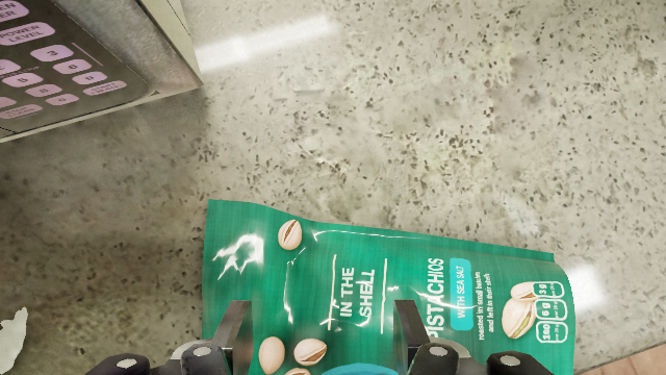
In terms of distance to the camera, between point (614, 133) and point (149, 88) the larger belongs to point (614, 133).
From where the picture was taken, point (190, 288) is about 28.7 cm away.
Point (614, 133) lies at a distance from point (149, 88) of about 27.4 cm.
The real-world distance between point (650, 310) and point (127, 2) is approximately 32.8 cm.
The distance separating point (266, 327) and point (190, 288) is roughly 5.2 cm.
